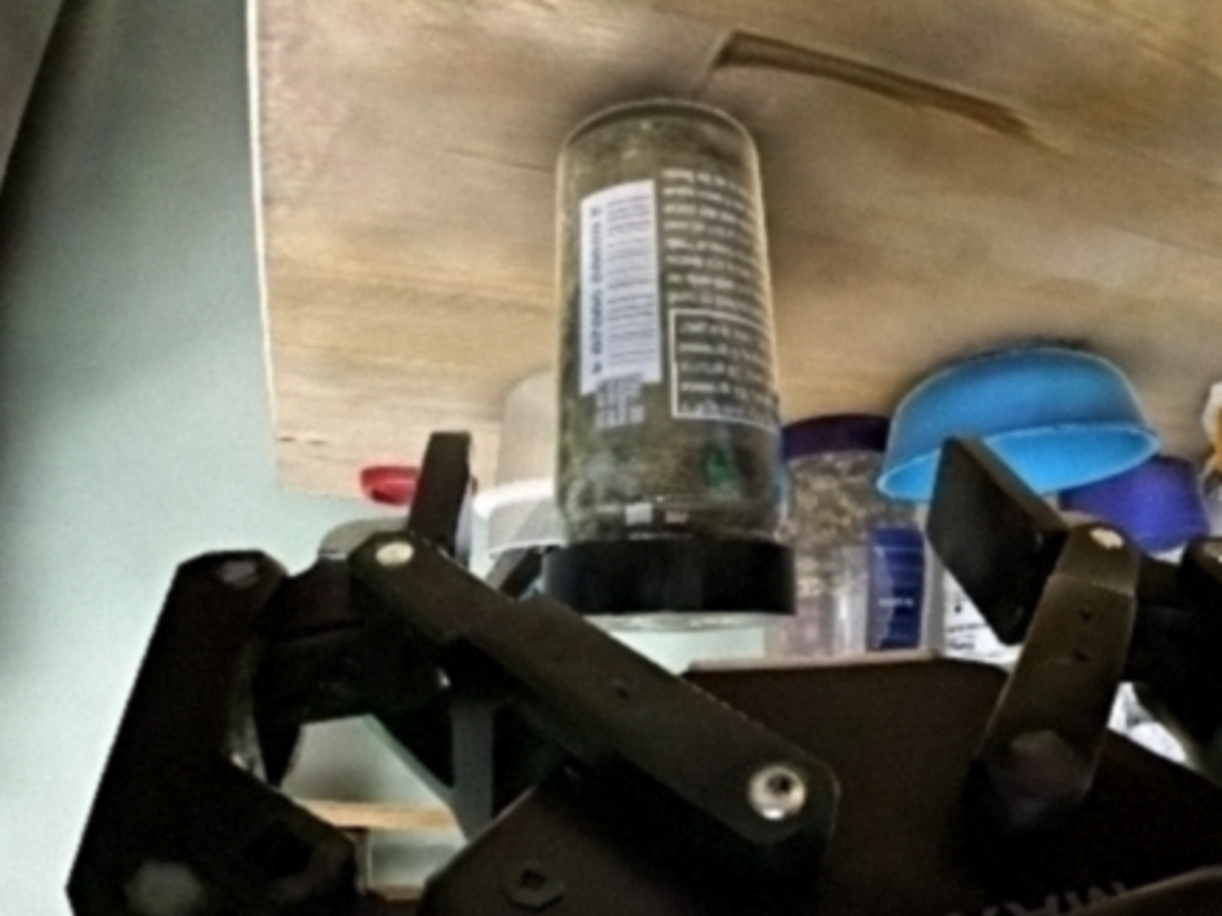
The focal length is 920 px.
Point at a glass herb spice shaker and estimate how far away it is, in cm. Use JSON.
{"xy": [675, 366], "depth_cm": 16.4}
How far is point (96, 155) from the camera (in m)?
0.64
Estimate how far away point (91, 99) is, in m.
0.66
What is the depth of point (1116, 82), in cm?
16.9
